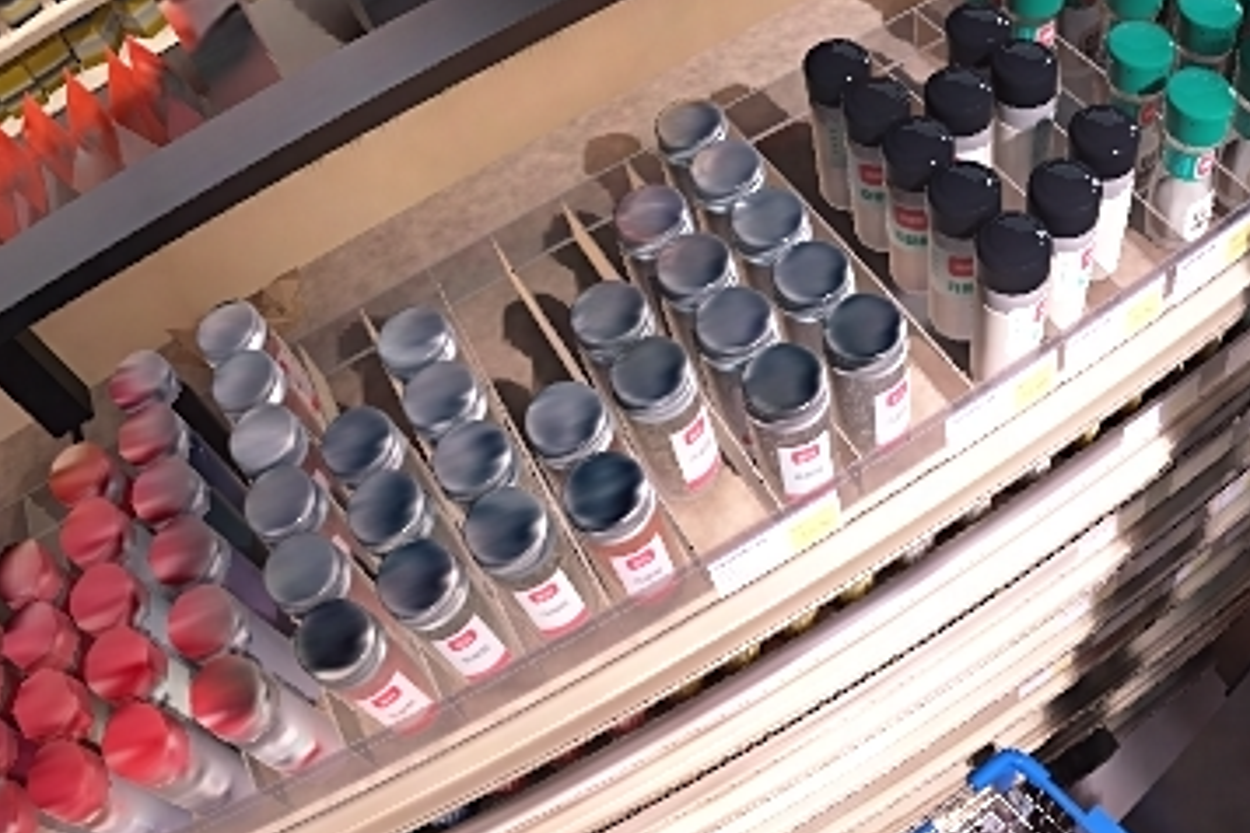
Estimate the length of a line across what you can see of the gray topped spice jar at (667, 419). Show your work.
Physical size ≈ 4.3 cm
Opposite edges: (627, 433), (707, 406)
Size in pixels = √((707 - 627)² + (433 - 406)²) = 84 px
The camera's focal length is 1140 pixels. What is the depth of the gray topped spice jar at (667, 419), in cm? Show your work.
Distance from the camera = focal length · physical size / size in pixels = 1140 · 4.3 / 84 = 58.4 cm
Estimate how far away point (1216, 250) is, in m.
0.607
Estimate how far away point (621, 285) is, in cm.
59.6
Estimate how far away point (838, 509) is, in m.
0.585
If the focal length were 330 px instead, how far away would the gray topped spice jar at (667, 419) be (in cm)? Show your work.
Distance from the camera = focal length · physical size / size in pixels = 330 · 4.3 / 84 = 16.9 cm
